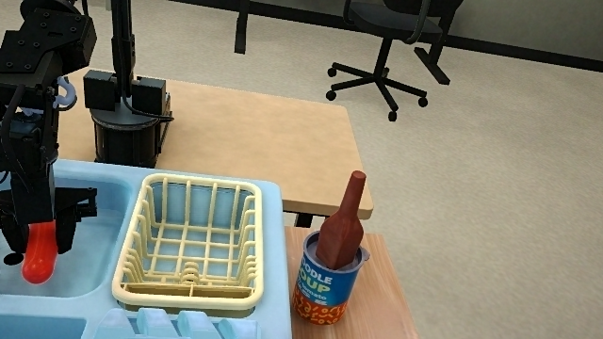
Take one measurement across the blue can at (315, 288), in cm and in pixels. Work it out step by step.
True size ≈ 5.9 cm
Opposite edges: (296, 283), (348, 299)
Apparent size = √((348 − 296)² + (299 − 283)²) = 54 px
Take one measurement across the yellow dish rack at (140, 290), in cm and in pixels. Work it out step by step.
True size ≈ 12.9 cm
Opposite edges: (124, 240), (262, 251)
Apparent size = √((262 − 124)² + (251 − 240)²) = 138 px
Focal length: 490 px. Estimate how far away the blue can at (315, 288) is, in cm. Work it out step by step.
Depth = focal length × true size ÷ apparent size = 490 × 5.9 ÷ 54 = 53.5 cm
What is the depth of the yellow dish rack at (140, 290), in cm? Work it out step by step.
Depth = focal length × true size ÷ apparent size = 490 × 12.9 ÷ 138 = 45.8 cm
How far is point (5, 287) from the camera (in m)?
0.46
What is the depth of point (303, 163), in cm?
86.4
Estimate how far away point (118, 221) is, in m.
0.57
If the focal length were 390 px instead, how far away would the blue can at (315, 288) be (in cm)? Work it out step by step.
Depth = focal length × true size ÷ apparent size = 390 × 5.9 ÷ 54 = 42.6 cm
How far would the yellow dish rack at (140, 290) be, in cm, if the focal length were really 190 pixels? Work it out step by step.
Depth = focal length × true size ÷ apparent size = 190 × 12.9 ÷ 138 = 17.8 cm
